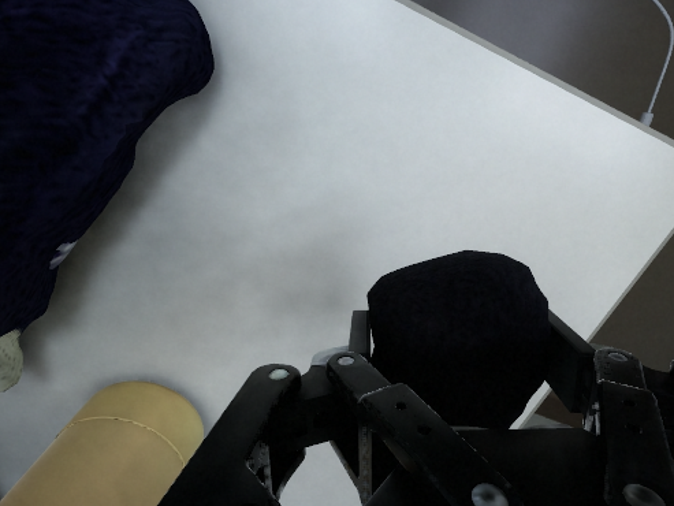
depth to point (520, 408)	127 millimetres
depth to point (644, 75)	998 millimetres
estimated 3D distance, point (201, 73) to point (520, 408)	220 millimetres
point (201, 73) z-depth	222 millimetres
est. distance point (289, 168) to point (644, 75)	1210 millimetres
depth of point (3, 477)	396 millimetres
